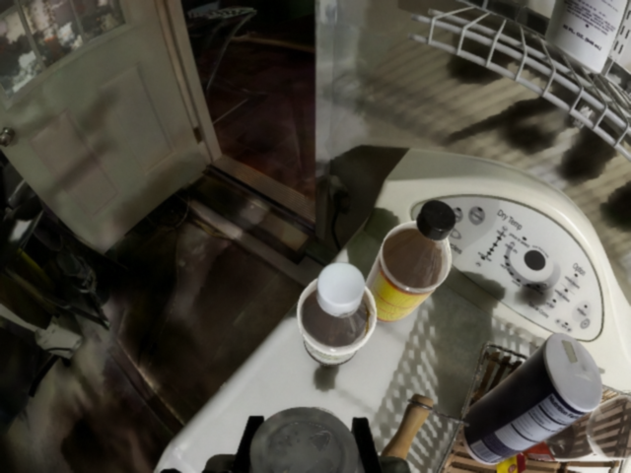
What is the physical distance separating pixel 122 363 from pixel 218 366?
55.1cm

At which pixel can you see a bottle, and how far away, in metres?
(399, 265), 0.223 metres

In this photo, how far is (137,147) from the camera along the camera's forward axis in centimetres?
107.0

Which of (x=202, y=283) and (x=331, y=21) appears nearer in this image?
(x=331, y=21)

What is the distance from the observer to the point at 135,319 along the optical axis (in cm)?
120.5

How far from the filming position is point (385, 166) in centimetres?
73.2

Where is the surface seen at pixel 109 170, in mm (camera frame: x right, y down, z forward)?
(-950, -303, 1009)

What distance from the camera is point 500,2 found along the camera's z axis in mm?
238

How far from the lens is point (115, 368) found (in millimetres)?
1055

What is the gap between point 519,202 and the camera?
267 millimetres

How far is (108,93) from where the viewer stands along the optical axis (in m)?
0.799

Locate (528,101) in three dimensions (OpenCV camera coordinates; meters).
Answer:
(0.398, -0.253, 0.364)

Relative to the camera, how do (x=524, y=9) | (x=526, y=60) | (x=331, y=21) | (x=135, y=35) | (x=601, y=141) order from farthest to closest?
(x=135, y=35) → (x=331, y=21) → (x=601, y=141) → (x=524, y=9) → (x=526, y=60)

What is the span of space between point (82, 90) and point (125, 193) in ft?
1.900

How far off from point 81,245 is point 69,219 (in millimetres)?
148

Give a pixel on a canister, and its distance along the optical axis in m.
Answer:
(519, 408), 0.157 m

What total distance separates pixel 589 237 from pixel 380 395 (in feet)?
1.081

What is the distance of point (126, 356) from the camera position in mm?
1096

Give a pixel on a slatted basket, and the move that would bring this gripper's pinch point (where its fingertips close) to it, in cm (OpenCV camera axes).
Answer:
[410, 420], offset (7.4, 4.2, 5.1)

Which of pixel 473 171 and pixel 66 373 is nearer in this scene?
pixel 473 171
